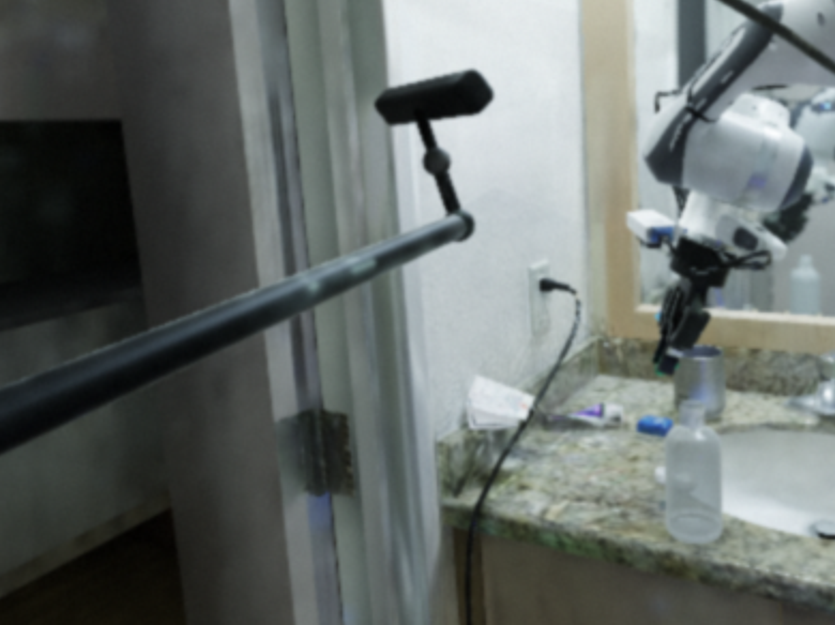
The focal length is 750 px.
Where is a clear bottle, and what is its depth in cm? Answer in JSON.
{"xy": [681, 456], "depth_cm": 86.8}
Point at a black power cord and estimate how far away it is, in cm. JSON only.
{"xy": [553, 285], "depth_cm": 126.0}
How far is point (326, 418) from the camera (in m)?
1.027
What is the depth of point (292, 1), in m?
0.941
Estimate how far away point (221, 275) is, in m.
1.116
